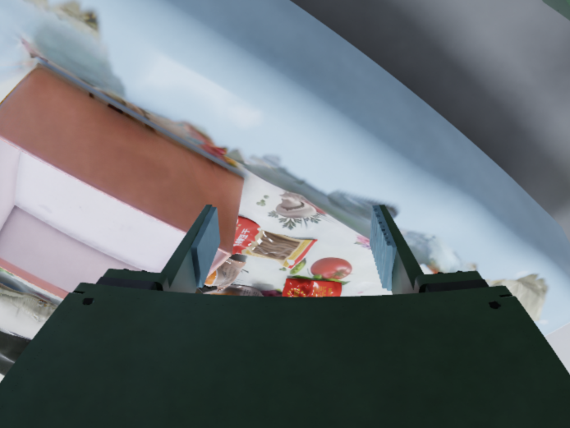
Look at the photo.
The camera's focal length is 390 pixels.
the red yellow packet near (268,242) in-plane fingertip correction (cm; use signs: + is right and down) ... [-5, 18]
forward gripper travel left to pixel (253,195) (cm) ... 26
remaining stroke from the fingertips to the red yellow packet near (268,242) (cm) ... 29
pixel (253,195) horizontal offset from tool tip (cm; use signs: + is right) ... -6
